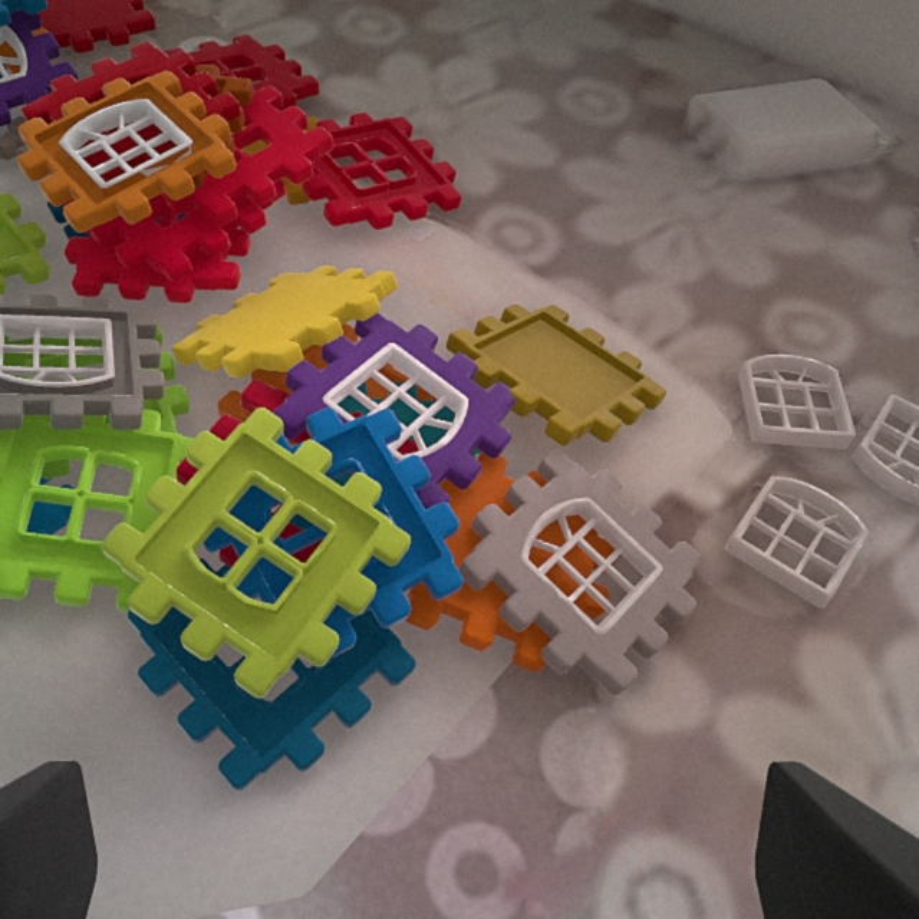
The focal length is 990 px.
- Looking at the fingertips, which is closer: the red waffle block seen at <405, 151> or the spot at <206, 468>?
- The spot at <206, 468>.
- How much more forward travel do the fingers need to be level with the yellow waffle block seen at <544, 358> in centimetres? Roughly is fine. Write numbers in words.
- Twenty-one centimetres.
- Is the yellow waffle block seen at <544, 358> positioned to the left or right of the gripper in this frame?
- Right.
- Q: in the gripper frame, how should the end effector translate to align with the white charger plug seen at <814, 124> in centimetres? Roughly is fine. Write numbers in words.
- Right: fourteen centimetres and up: four centimetres.
- Am I to the right of the white window insert seen at <847, 520>, meaning I should slide left?
- No.
- Report the horizontal and vertical correction that brings the gripper in line with the spot at <783, 155>. Give it in centimetres. Roughly is fine. Write numbers in words.
- Right: thirteen centimetres and up: three centimetres.
- What is the fingertip distance to the grey waffle block seen at <486, 559> in centimetres? Roughly is fine. Write numbers in words.
- Fifteen centimetres.
- Current distance from fingertips to the lime waffle block seen at <208, 504> in centimetres? Roughly is fine. Write numbers in words.
- Fourteen centimetres.
